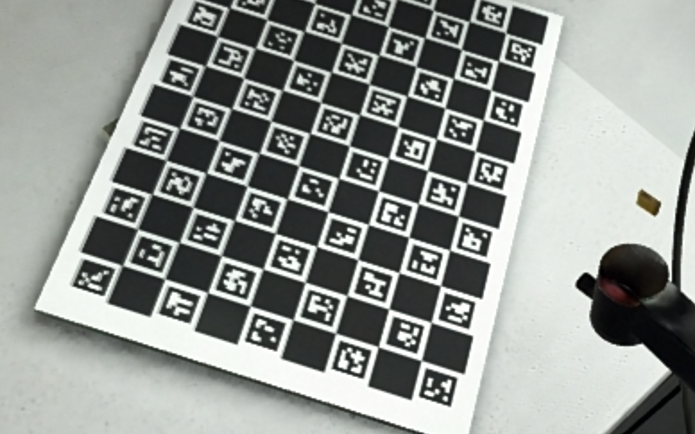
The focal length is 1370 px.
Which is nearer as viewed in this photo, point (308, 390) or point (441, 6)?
point (308, 390)

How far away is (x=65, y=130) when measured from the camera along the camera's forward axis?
0.996m

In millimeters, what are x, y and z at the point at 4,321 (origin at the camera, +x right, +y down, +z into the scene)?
(-228, 70, 909)

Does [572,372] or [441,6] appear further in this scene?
[441,6]

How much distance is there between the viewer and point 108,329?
0.889 metres

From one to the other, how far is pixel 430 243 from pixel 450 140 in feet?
0.299

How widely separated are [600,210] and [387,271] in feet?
0.573

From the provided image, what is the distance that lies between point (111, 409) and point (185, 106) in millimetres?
233

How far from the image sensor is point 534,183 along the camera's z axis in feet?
3.329

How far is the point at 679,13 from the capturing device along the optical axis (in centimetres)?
112.2

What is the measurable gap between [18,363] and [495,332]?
0.320 meters

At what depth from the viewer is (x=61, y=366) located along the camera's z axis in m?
0.896

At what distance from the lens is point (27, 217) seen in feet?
3.128

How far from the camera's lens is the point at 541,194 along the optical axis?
3.314ft

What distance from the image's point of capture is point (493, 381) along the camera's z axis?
924 mm

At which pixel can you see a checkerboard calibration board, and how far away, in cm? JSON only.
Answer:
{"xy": [328, 271], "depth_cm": 93.9}

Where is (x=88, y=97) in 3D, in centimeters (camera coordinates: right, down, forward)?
(-19.2, -8.8, 101.4)
